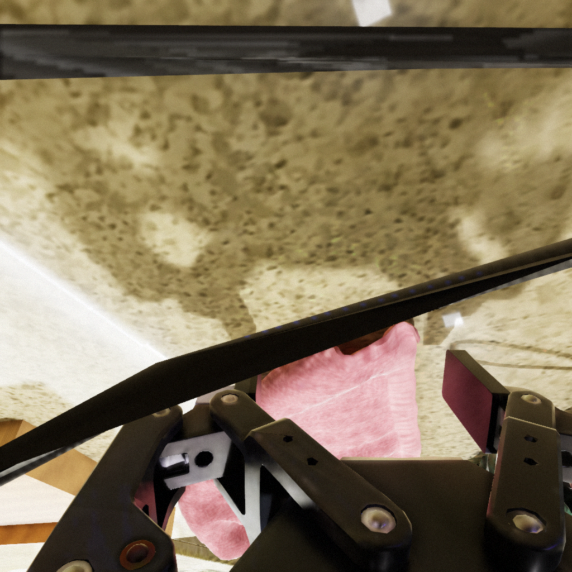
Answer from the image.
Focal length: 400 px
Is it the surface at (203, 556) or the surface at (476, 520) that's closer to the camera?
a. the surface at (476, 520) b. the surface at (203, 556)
a
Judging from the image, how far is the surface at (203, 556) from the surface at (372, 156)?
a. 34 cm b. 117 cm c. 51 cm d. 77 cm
d
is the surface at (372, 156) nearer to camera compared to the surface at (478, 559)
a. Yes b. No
b
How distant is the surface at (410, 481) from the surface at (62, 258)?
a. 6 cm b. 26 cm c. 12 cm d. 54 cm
c
